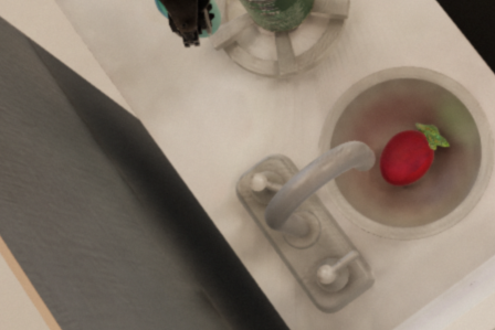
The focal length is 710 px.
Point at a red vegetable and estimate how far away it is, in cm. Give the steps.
Position in the image: (417, 151)
Endpoints: (384, 179), (436, 128)
Size in the image = √((436 − 384)² + (179 − 128)²) = 73 px
Actual size ≈ 7.3 cm
Distance = focal length × actual size / size in the image = 710 × 7.3 / 73 = 71.0 cm
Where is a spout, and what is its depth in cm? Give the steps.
Position in the image: (338, 158)
Endpoints: (276, 230), (360, 142)
Size in the image = √((360 − 276)² + (230 − 142)²) = 122 px
Actual size ≈ 9.2 cm
Distance = focal length × actual size / size in the image = 710 × 9.2 / 122 = 53.5 cm
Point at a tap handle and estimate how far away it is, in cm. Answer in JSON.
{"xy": [338, 276], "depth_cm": 62.1}
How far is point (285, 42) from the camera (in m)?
0.661
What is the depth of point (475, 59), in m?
0.664
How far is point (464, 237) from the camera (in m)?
0.653
